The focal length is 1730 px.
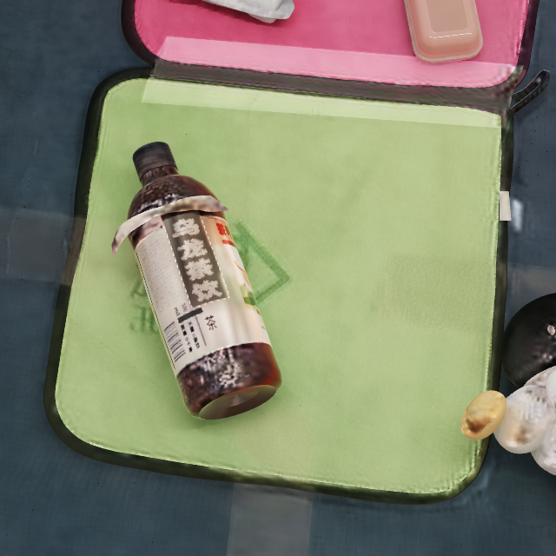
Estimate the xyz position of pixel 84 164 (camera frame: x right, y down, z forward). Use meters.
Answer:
(-0.136, -0.080, 1.223)

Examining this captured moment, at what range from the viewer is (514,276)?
1.194m

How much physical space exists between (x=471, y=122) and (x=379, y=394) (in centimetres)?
21.5

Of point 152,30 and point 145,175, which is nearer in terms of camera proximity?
point 145,175

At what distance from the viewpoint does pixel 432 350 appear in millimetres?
1171

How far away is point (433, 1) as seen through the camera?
1.243 m

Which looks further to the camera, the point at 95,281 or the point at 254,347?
the point at 95,281

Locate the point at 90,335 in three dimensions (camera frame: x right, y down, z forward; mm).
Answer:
(-127, 39, 1175)

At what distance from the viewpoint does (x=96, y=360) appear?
1.169 meters

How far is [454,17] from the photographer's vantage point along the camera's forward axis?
1238 millimetres

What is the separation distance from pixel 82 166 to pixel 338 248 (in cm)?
19.0

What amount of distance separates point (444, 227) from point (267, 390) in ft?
0.595

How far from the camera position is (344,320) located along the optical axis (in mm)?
1179

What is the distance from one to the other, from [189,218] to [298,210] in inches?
4.00

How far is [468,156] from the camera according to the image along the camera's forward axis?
1225 millimetres

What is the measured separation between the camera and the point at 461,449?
1.145m

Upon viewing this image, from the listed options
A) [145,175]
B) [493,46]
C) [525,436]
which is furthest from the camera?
[493,46]
